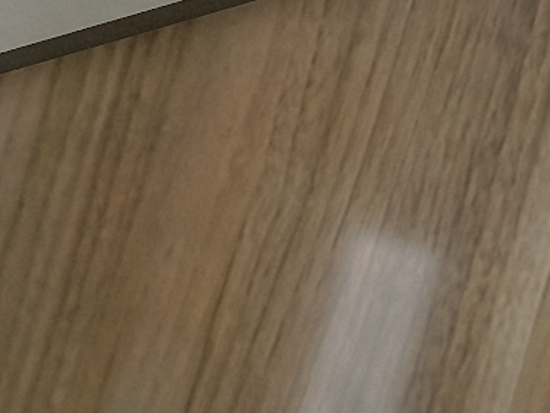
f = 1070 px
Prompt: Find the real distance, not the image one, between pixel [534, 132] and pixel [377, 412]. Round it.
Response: 9 cm

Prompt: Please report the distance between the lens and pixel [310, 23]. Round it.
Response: 29 cm

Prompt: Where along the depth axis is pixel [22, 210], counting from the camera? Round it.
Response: 28 cm

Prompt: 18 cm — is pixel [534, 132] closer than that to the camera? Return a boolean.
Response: false

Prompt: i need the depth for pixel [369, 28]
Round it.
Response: 29 cm

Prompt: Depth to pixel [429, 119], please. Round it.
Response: 29 cm

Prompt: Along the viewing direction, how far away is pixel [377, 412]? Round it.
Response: 28 cm

